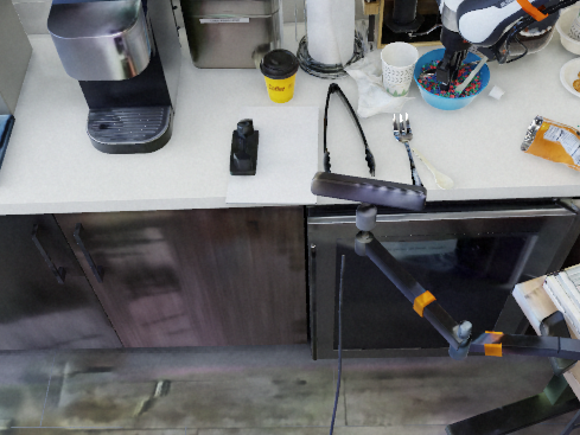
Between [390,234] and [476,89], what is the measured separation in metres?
0.396

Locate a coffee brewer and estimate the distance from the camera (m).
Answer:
(101, 20), 1.370 m

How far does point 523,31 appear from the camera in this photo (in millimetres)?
1628

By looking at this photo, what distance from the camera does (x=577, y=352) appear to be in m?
0.974

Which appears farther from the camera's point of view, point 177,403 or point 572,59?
point 177,403

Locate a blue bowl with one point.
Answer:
(438,100)

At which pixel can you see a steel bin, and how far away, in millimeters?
(234,16), 1630 millimeters

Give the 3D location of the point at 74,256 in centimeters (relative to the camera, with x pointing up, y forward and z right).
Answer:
(-10.0, 172.9, -55.1)

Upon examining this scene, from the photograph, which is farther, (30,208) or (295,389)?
(295,389)

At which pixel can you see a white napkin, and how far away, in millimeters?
[369, 78], 1694 millimeters

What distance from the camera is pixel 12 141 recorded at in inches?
64.80

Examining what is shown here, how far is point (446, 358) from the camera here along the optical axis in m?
2.200

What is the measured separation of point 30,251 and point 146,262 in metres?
0.291

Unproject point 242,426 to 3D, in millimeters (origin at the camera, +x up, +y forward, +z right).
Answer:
(-644, 2089, -146)

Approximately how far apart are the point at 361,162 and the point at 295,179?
155 millimetres

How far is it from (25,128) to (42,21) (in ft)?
1.175

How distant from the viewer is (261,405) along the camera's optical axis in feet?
6.972

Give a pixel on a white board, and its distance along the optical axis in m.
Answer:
[269, 171], 1.556 m

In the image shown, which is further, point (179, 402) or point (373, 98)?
point (179, 402)

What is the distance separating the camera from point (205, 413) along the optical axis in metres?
2.117

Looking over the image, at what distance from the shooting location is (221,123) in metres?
1.654

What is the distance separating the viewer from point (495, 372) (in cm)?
216.6
